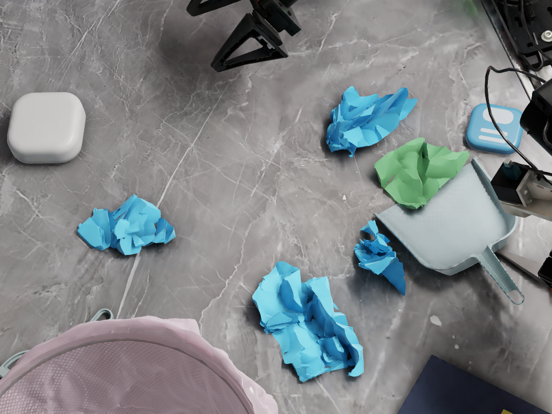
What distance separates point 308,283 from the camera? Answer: 1.4 m.
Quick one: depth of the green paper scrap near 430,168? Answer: 1.4 m.
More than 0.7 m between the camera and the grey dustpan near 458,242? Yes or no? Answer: Yes.
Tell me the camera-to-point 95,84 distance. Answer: 1.6 m.
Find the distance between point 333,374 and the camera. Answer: 1.3 m.
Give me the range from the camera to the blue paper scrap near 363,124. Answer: 1.5 m.
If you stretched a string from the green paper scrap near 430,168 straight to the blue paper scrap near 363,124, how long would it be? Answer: 0.1 m.
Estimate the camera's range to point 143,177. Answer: 1.5 m.
